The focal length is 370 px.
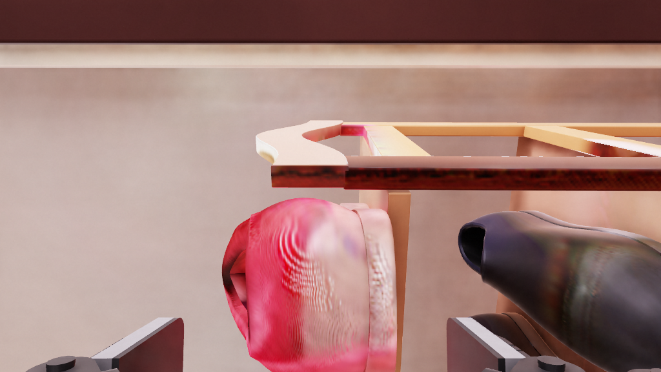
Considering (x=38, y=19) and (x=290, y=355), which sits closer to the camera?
(x=290, y=355)

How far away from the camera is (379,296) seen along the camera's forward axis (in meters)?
0.153

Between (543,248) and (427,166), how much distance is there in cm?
14.9

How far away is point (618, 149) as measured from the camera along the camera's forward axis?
0.264m

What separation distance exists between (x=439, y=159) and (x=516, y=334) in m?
0.275

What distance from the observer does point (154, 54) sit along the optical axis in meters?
0.482

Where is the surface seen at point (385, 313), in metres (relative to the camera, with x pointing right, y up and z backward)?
(0.022, -0.052, -0.152)

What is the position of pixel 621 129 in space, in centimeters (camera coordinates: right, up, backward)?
(31.2, 6.0, -39.6)

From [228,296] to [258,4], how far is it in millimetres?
346

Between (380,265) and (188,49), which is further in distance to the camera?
(188,49)

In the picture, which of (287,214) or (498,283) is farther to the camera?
(498,283)

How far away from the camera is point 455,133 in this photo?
0.399 meters

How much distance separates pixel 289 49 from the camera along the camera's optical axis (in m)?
0.478

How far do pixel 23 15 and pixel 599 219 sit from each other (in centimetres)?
64.9

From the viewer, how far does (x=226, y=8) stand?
442 millimetres

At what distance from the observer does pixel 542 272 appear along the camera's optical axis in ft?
0.877

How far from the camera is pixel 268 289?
0.157 m

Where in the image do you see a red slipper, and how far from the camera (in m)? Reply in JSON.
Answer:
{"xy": [330, 312], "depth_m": 0.150}
